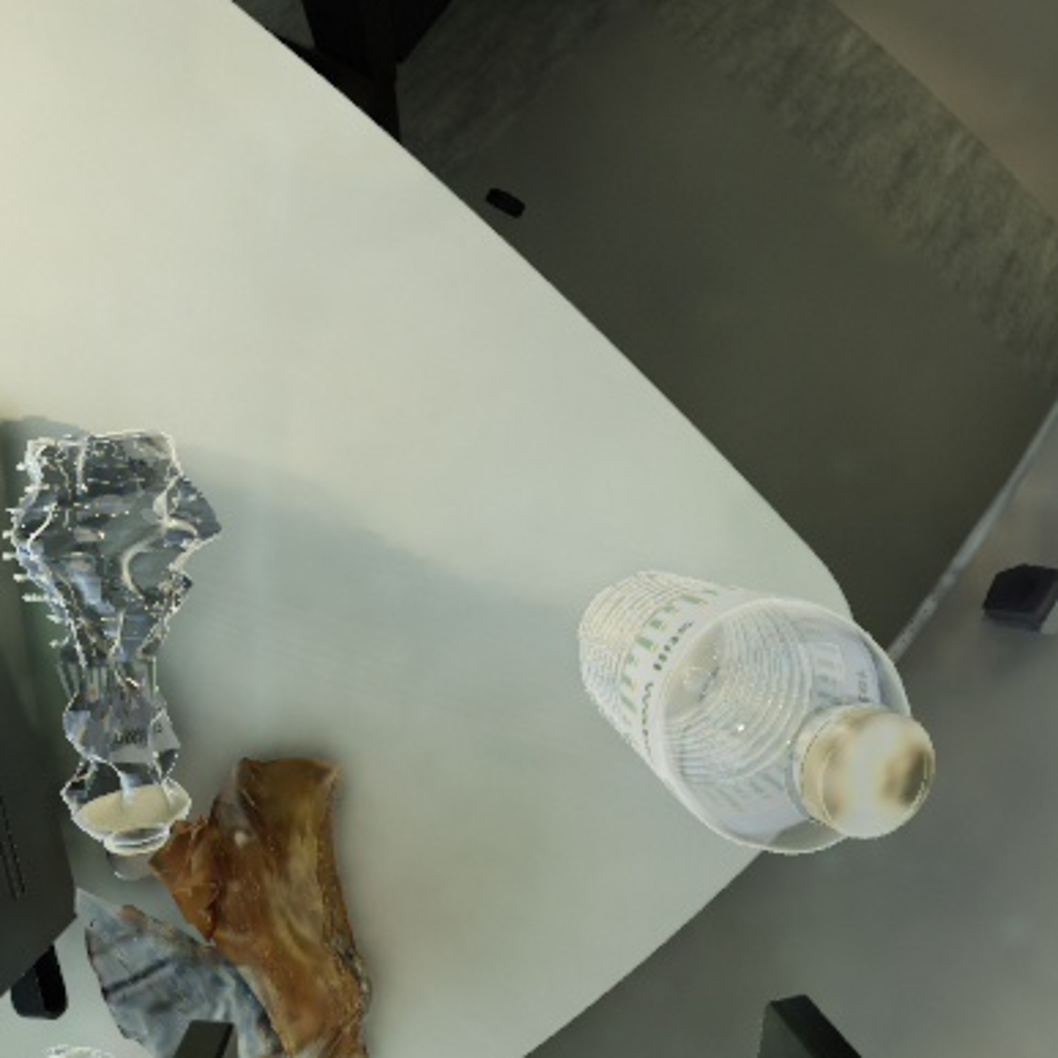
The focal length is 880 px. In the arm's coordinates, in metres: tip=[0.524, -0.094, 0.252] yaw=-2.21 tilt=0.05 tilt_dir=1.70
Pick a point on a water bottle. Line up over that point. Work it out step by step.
Water bottle: at (712, 701)
Spot straight below the gripper: (467, 731)
Error right in the picture ≈ 0.050 m
Error up in the picture ≈ 0.048 m
Picture right, in the arm's axes = (cos(yaw), sin(yaw)) = (cos(-2.21), sin(-2.21)) = (-0.597, -0.803)
Picture up, in the arm's axes = (-sin(yaw), cos(yaw)) = (0.803, -0.597)
Move = error right * picture right + error up * picture up = 0.050 * (-0.597, -0.803) + 0.048 * (0.803, -0.597) = (0.009, -0.069) m
Goal = tip + move = (0.524, -0.094) + (0.009, -0.069) = (0.533, -0.163) m
Length of the move = sqrt(0.009^2 + (-0.069)^2) = 0.070 m
Already lined up (within 0.02 m)? 0.070 >= 0.02, so no
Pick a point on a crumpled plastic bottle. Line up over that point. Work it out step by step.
Crumpled plastic bottle: at (127, 567)
Spot straight below the gripper: (467, 731)
Error right in the picture ≈ -0.126 m
Error up in the picture ≈ 0.069 m
Picture right, in the arm's axes = (cos(yaw), sin(yaw)) = (cos(-2.21), sin(-2.21)) = (-0.597, -0.803)
Picture up, in the arm's axes = (-sin(yaw), cos(yaw)) = (0.803, -0.597)
Move = error right * picture right + error up * picture up = -0.126 * (-0.597, -0.803) + 0.069 * (0.803, -0.597) = (0.131, 0.060) m
Goal = tip + move = (0.524, -0.094) + (0.131, 0.060) = (0.655, -0.034) m
Length of the move = sqrt(0.131^2 + 0.060^2) = 0.144 m
Already lined up (within 0.02 m)? 0.144 >= 0.02, so no
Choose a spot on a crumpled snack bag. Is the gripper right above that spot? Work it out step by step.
Crumpled snack bag: at (258, 974)
Spot straight below the gripper: (467, 731)
Error right in the picture ≈ -0.080 m
Error up in the picture ≈ -0.095 m
Picture right, in the arm's axes = (cos(yaw), sin(yaw)) = (cos(-2.21), sin(-2.21)) = (-0.597, -0.803)
Picture up, in the arm's axes = (-sin(yaw), cos(yaw)) = (0.803, -0.597)
Move = error right * picture right + error up * picture up = -0.080 * (-0.597, -0.803) + (-0.095) * (0.803, -0.597) = (-0.029, 0.121) m
Goal = tip + move = (0.524, -0.094) + (-0.029, 0.121) = (0.495, 0.027) m
Length of the move = sqrt((-0.029)^2 + 0.121^2) = 0.124 m
Lined up (within 0.02 m)? 0.124 >= 0.02, so no
